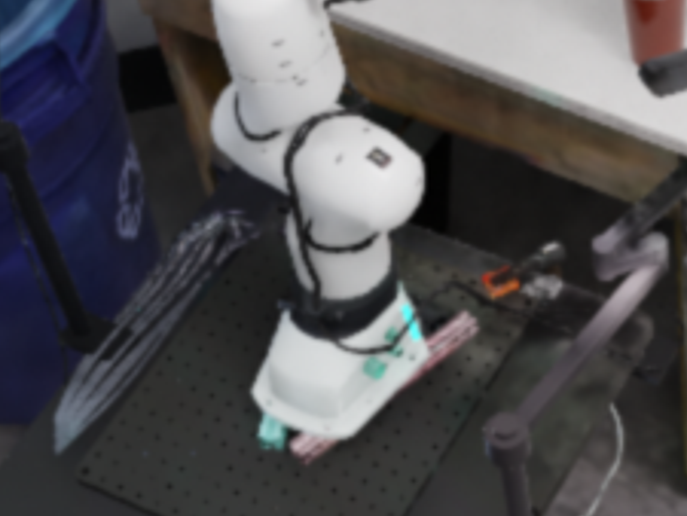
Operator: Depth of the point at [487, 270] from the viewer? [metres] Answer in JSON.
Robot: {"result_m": 2.73}
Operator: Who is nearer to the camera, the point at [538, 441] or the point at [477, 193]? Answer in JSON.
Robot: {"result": "point at [538, 441]"}
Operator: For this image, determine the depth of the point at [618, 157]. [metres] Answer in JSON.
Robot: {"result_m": 2.78}
